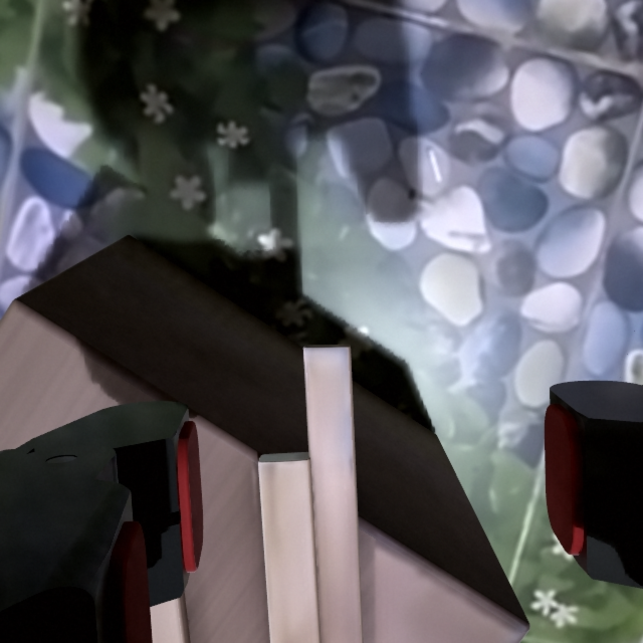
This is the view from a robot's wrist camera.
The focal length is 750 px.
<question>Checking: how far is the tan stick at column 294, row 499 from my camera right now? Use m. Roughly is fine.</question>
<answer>0.27 metres</answer>
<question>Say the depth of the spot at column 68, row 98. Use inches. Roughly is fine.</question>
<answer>20 inches</answer>
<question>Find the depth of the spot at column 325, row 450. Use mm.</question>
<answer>269 millimetres</answer>
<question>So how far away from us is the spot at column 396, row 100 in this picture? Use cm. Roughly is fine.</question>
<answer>50 centimetres</answer>
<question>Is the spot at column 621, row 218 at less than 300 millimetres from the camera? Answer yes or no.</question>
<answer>No</answer>
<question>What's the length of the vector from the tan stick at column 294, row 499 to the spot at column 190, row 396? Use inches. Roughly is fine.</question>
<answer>2 inches</answer>
